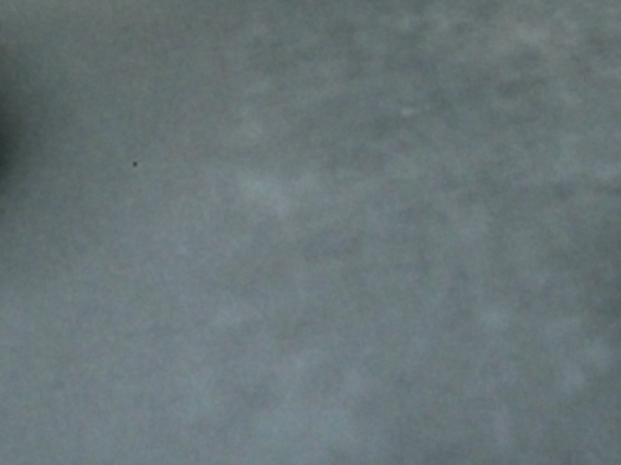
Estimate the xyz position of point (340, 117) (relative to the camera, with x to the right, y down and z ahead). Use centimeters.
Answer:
(0.9, -3.5, 21.7)

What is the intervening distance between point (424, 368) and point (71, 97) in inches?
5.23

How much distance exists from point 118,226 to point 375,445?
0.093m

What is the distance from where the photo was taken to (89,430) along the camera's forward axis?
0.608 ft

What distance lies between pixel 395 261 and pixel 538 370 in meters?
0.048

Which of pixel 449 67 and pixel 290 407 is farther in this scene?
pixel 449 67

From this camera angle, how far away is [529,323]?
0.188 metres

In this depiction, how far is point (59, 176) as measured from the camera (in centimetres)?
21.4

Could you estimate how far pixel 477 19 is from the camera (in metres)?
0.229

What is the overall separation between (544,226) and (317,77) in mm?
83

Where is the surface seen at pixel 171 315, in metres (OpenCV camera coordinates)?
(-0.036, 0.022, 0.196)

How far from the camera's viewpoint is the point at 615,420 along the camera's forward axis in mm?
177

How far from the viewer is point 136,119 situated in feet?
0.724

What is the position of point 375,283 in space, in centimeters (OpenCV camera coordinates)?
(1.8, 1.4, 19.5)

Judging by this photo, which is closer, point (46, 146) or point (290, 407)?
point (290, 407)

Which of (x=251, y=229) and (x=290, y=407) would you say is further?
(x=251, y=229)

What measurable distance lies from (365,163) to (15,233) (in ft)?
0.327

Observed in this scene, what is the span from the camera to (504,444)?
0.579 feet

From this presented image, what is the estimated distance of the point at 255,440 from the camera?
0.181m

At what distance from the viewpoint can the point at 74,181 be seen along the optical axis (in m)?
0.213

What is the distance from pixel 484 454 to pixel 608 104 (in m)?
0.113
